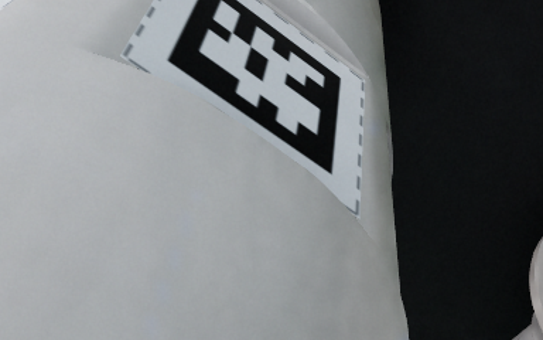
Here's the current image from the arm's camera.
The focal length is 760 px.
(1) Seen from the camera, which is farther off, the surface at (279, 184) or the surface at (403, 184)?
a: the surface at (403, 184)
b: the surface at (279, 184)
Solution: a
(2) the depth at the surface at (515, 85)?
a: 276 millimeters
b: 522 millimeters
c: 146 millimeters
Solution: c
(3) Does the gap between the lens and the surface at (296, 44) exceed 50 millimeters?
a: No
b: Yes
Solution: b
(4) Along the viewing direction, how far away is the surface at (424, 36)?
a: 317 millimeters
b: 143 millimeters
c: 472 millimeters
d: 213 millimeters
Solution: b
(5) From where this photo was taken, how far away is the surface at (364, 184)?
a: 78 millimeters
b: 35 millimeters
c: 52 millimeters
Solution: a
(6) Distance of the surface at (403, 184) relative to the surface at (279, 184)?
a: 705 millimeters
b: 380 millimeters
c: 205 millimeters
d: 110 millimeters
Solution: d
